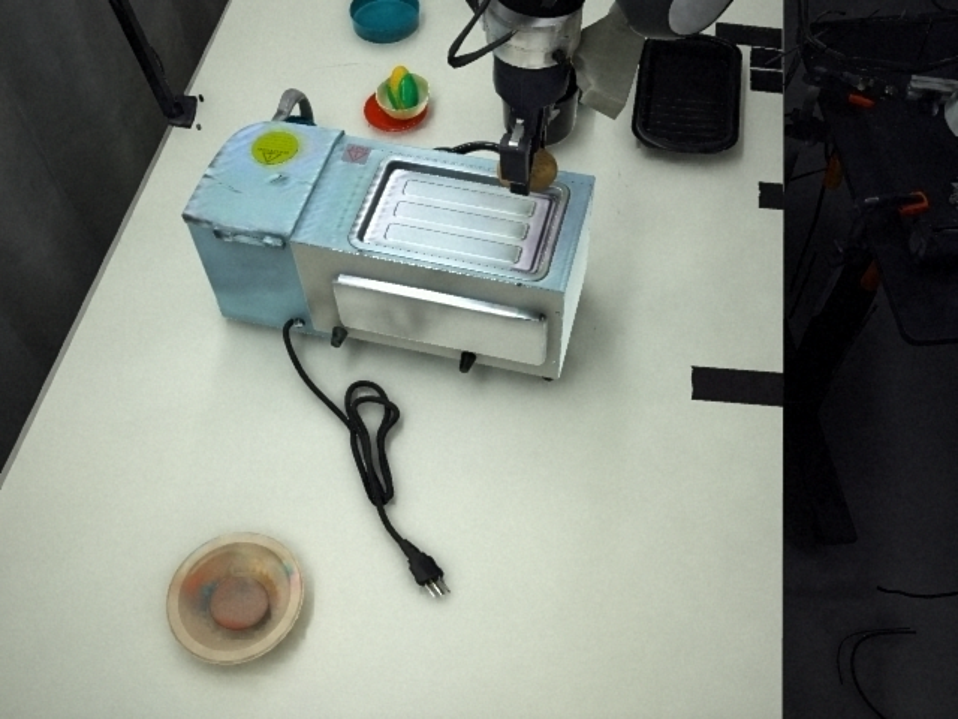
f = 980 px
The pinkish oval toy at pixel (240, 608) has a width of 6.4 centimeters.
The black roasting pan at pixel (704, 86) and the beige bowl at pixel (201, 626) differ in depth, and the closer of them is the beige bowl.
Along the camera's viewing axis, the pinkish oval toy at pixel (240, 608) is 106.1 centimeters out.
